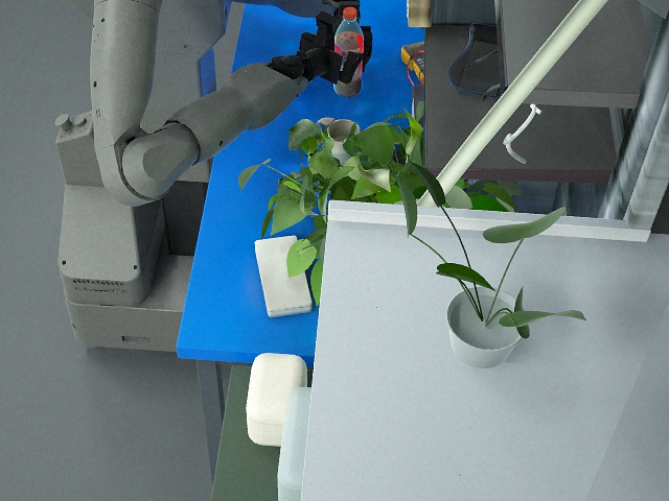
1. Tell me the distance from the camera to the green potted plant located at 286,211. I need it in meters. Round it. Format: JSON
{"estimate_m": 2.0}
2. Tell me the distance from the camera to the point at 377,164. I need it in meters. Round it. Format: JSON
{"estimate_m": 2.0}
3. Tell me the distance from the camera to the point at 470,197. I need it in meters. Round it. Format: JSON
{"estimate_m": 2.0}
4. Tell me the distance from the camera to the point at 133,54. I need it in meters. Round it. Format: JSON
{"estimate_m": 1.8}
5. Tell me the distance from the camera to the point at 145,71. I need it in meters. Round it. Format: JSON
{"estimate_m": 1.8}
